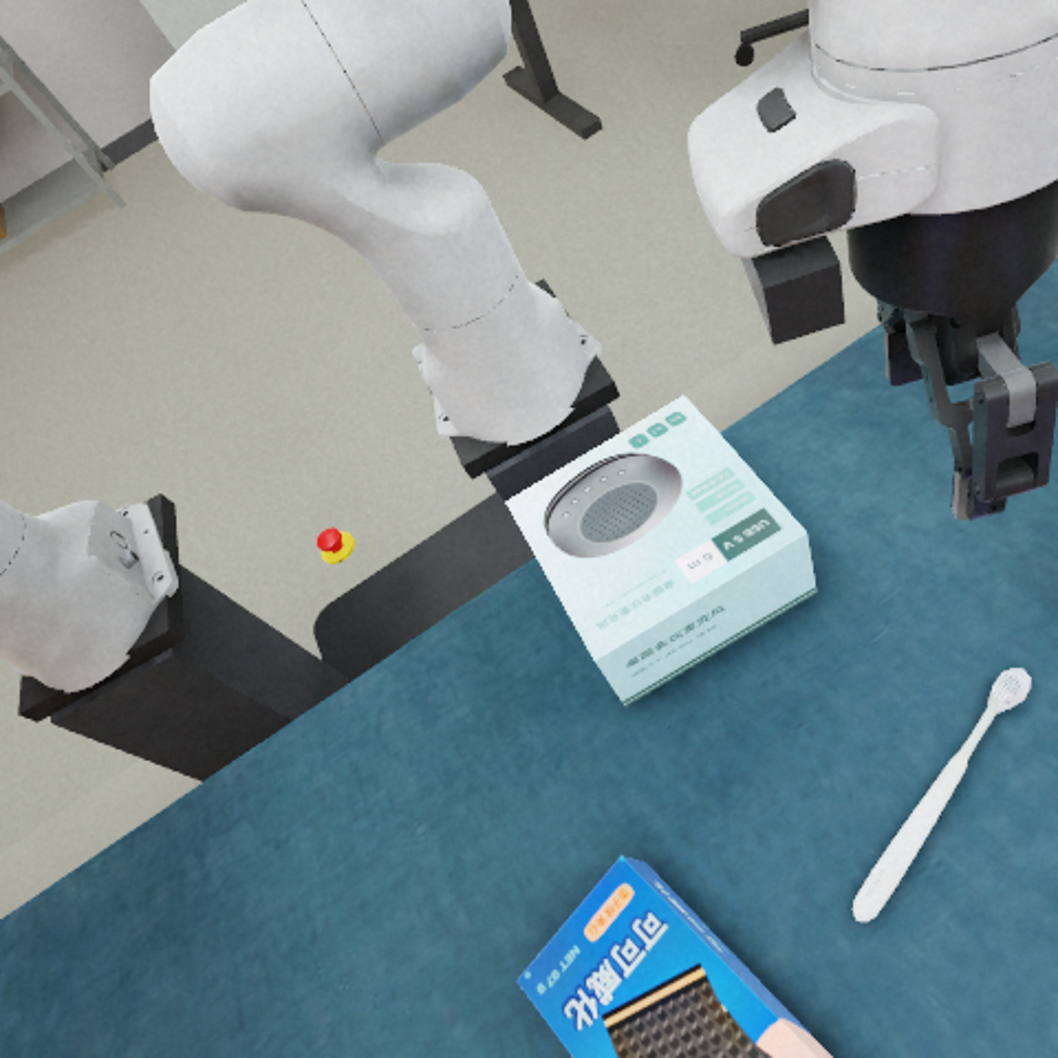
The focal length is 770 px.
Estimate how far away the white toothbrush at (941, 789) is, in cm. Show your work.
Physical size ≈ 19.0 cm
Edges: (855, 916), (1023, 670)
Apparent size = sqrt((1023 - 855)^2 + (916 - 670)^2) = 298 px
Distance = focal length * physical size / apparent size = 770 * 19.0 / 298 = 49.1 cm
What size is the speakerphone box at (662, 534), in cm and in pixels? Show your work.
Physical size ≈ 18.6 cm
Edges: (606, 441), (729, 645)
Apparent size = sqrt((729 - 606)^2 + (645 - 441)^2) = 238 px
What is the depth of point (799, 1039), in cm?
40.6
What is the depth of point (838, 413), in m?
0.678
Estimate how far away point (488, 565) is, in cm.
142.9
